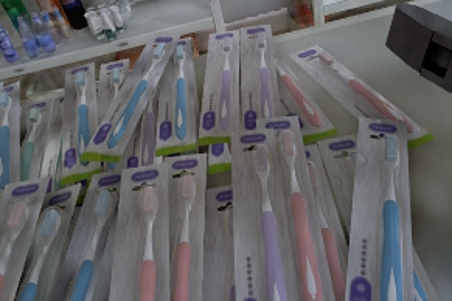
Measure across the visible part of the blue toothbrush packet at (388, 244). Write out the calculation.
Real size: about 4.5 cm
Edges: (349, 242), (411, 246)
Apparent size = sqrt((411 - 349)^2 + (246 - 242)^2) = 62 px
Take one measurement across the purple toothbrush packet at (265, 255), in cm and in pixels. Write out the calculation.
Real size: about 4.5 cm
Edges: (234, 258), (291, 254)
Apparent size = sqrt((291 - 234)^2 + (258 - 254)^2) = 57 px
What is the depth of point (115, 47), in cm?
207.2
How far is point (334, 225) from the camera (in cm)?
37.3
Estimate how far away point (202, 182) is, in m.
0.421
